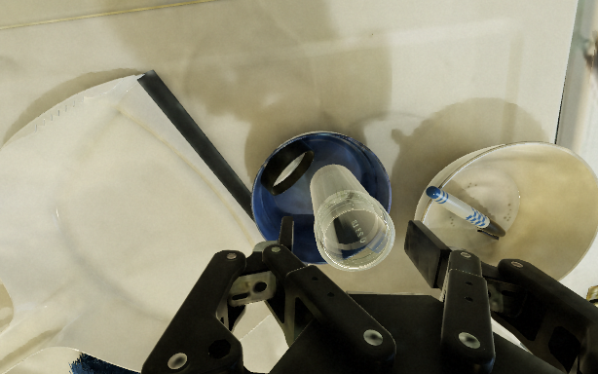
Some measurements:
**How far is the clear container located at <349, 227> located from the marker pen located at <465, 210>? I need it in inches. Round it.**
4

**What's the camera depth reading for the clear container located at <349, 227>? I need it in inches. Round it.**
8

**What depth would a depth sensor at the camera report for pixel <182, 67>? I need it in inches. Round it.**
9

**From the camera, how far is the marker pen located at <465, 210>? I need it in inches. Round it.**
8

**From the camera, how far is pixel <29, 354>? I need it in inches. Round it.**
9

